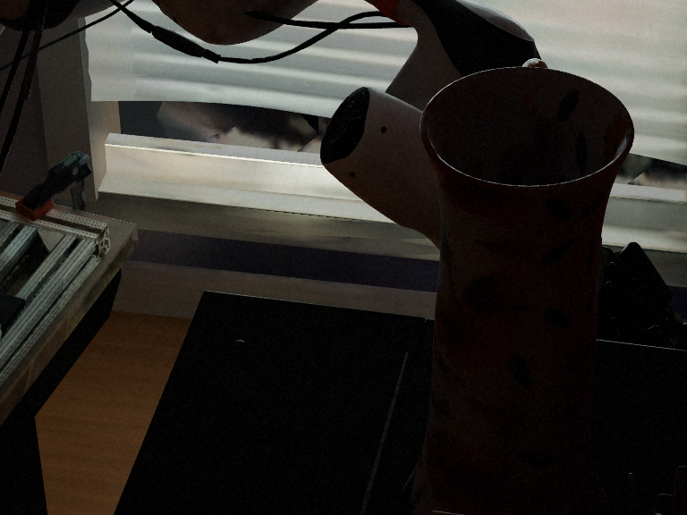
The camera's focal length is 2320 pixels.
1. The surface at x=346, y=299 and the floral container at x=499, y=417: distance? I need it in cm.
222 cm
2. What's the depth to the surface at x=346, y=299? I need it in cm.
370 cm
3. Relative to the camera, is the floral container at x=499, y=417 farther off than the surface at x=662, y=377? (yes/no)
no
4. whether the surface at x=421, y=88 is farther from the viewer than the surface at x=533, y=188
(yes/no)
yes
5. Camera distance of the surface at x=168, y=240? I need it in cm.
370 cm
